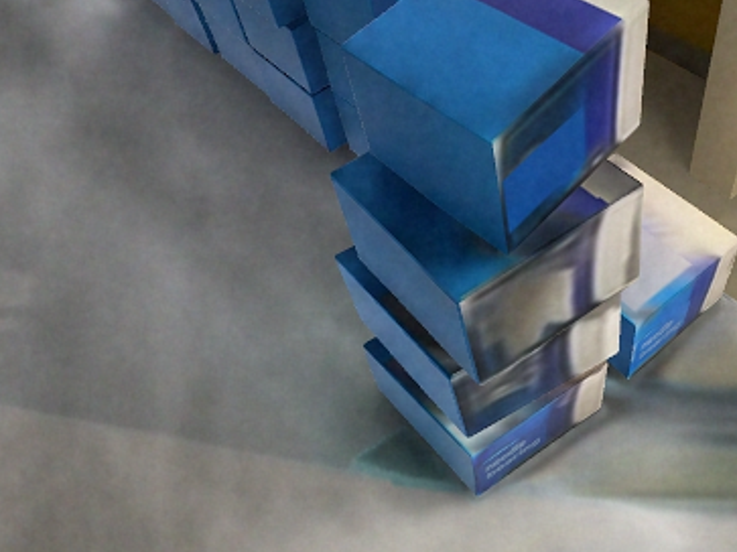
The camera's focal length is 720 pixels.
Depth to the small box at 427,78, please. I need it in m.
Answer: It's 0.116 m away.
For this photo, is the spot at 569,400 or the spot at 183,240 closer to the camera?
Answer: The spot at 569,400 is in front.
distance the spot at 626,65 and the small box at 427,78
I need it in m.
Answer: Just about 0.034 m.
